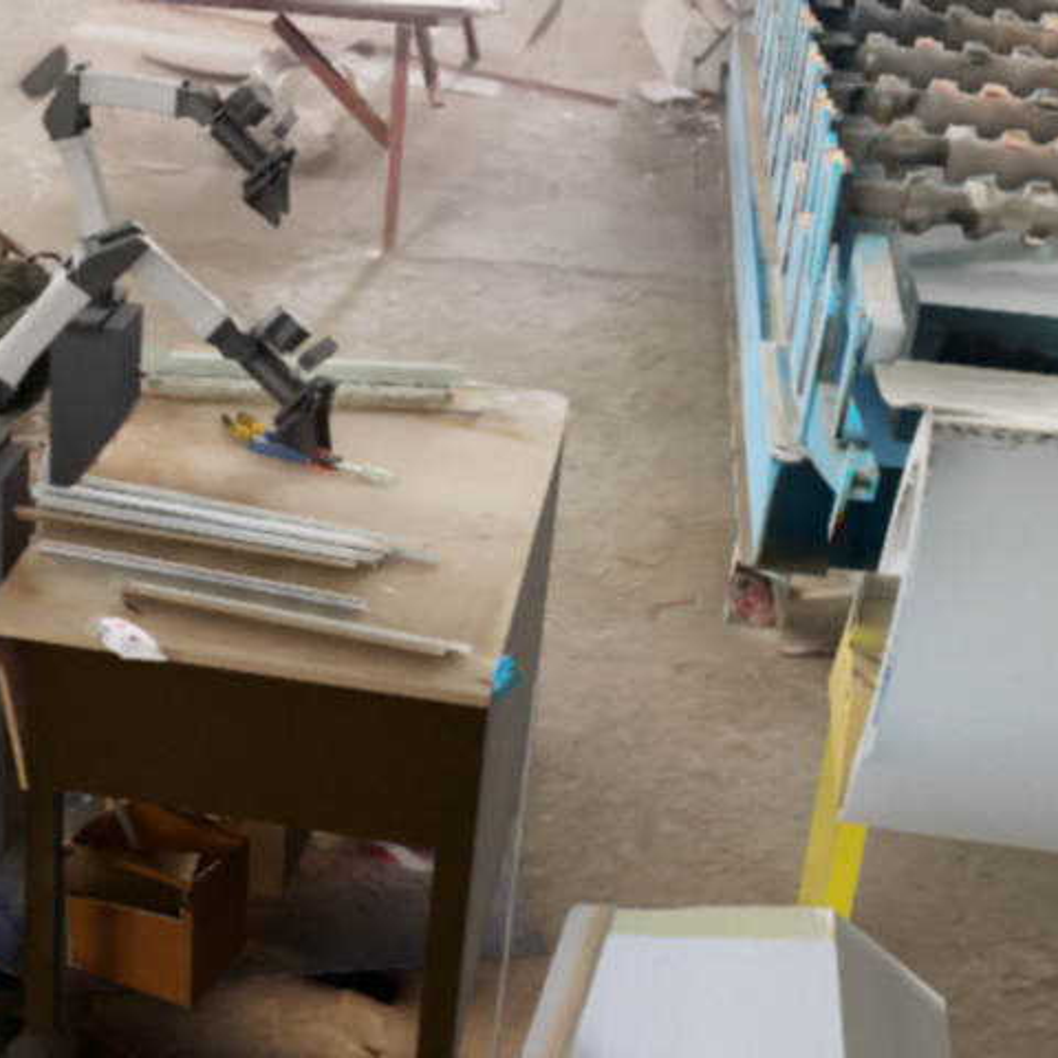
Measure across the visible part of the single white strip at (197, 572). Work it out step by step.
True size ~ 50.8 cm
Edge pixels: (37, 542), (367, 604)
Apparent size = sqrt((367 - 37)**2 + (604 - 542)**2) = 336 px
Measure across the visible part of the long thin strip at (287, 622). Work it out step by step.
True size ~ 49.2 cm
Edge pixels: (116, 588), (449, 655)
Apparent size = sqrt((449 - 116)**2 + (655 - 588)**2) = 340 px
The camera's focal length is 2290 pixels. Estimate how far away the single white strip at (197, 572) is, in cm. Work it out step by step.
Distance from the camera = focal length * true size / apparent size = 2290 * 50.8 / 336 = 346.2 cm
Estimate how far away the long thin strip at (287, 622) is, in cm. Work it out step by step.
Distance from the camera = focal length * true size / apparent size = 2290 * 49.2 / 340 = 331.4 cm
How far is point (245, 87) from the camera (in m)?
4.06
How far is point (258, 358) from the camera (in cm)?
371.3
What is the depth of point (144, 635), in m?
3.20
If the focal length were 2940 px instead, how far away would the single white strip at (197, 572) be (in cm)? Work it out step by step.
Distance from the camera = focal length * true size / apparent size = 2940 * 50.8 / 336 = 444.5 cm
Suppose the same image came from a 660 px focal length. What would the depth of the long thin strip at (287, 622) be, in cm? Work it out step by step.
Distance from the camera = focal length * true size / apparent size = 660 * 49.2 / 340 = 95.5 cm
